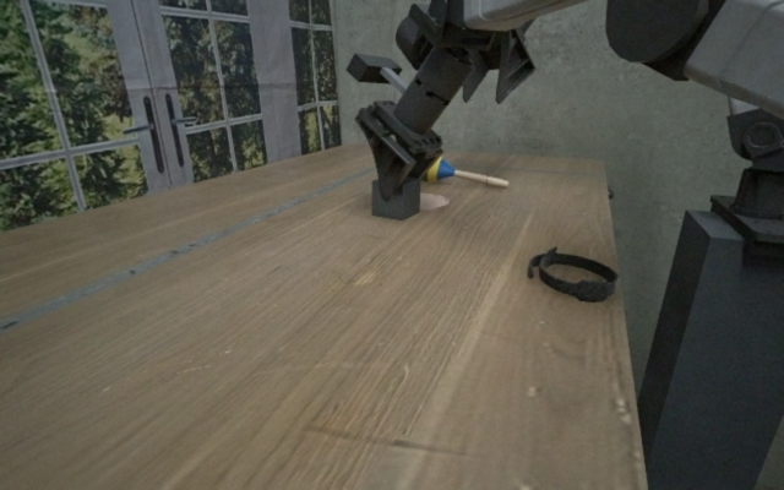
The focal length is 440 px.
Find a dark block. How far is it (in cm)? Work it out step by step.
Position in the image: (406, 191)
Edge pixels: (372, 198), (420, 198)
Apparent size = 420 − 372 = 48 px
Real size ≈ 7.1 cm
Depth = focal length × real size ÷ apparent size = 440 × 7.1 ÷ 48 = 65.1 cm
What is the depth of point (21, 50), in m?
0.55
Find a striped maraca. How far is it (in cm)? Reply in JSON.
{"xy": [442, 168], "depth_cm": 82.1}
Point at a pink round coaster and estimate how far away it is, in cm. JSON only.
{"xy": [434, 201], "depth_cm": 70.3}
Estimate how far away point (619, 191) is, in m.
1.12
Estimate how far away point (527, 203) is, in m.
0.71
